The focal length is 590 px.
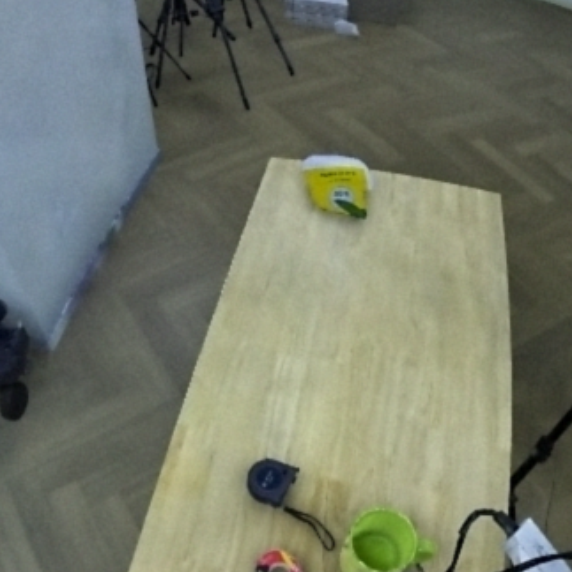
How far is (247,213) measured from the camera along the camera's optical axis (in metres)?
2.191

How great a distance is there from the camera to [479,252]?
1.134m

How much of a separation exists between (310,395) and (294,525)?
8.30 inches

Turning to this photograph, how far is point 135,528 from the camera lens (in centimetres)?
137.7

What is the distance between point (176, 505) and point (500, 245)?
81.1cm

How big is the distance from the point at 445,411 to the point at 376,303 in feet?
0.763

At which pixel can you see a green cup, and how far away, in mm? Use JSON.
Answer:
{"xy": [376, 558], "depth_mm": 714}

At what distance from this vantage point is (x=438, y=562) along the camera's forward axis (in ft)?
2.369

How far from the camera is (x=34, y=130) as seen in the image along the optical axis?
1.463 meters

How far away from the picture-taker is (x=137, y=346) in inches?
69.60

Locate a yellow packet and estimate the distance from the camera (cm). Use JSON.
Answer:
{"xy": [344, 176], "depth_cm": 119.7}

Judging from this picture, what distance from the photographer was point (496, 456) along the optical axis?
837 mm

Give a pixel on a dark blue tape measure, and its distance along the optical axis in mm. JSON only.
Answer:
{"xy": [271, 491], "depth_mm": 749}

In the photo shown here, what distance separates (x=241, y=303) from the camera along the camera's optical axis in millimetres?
1011

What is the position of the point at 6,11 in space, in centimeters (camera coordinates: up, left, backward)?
(70.5, 63.4, -122.3)

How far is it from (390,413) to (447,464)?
0.387 feet

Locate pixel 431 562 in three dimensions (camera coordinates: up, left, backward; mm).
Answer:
(-366, -207, -722)
